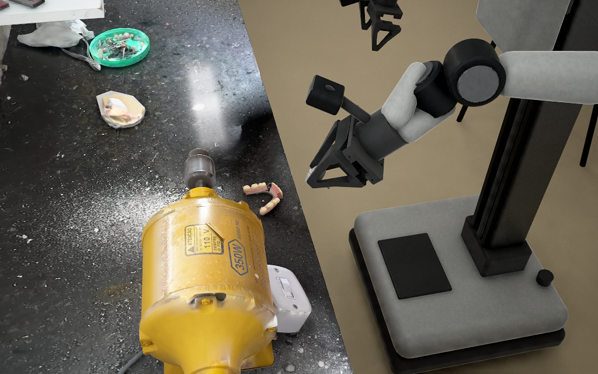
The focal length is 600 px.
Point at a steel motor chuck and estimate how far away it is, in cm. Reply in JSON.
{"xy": [194, 172], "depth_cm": 74.8}
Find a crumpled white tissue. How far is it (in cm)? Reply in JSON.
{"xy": [68, 33], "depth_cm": 113.1}
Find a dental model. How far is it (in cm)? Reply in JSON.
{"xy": [125, 111], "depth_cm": 100.1}
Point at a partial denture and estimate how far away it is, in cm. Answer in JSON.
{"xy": [263, 188], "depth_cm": 89.1}
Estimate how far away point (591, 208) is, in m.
2.05
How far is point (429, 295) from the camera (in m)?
1.58
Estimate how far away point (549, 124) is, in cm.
127.2
